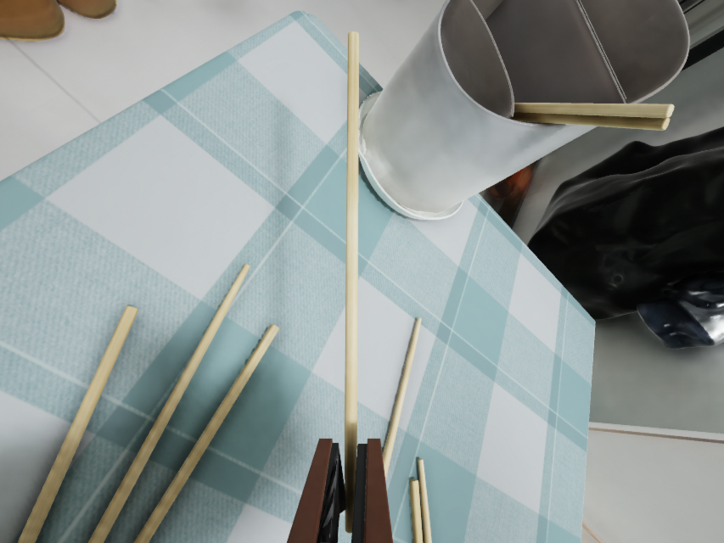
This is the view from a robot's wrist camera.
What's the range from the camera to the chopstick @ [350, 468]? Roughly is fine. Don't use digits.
Twelve centimetres
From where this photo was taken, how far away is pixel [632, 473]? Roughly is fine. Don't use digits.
Fifty-four centimetres
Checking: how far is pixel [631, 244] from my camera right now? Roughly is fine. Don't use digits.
Forty-four centimetres
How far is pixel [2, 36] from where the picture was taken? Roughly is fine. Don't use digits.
Fifty-four centimetres
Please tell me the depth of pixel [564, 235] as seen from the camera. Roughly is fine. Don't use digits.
Fifty-one centimetres
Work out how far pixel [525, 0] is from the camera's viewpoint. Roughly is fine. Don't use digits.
Twenty-two centimetres
